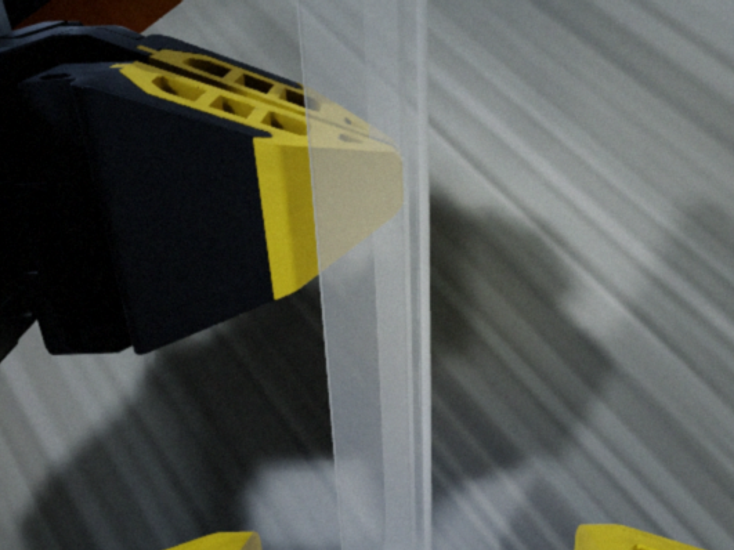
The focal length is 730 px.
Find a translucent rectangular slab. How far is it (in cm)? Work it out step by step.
Position in the image: (389, 224)
Edge pixels: (319, 276), (429, 275)
Size in pixels = √((429 - 319)² + (276 - 275)²) = 110 px
Actual size ≈ 1.1 cm
Depth = focal length · actual size / size in pixels = 730 · 1.1 / 110 = 7.3 cm
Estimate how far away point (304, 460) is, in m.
0.313
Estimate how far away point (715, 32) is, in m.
0.353
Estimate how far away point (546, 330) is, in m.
0.313
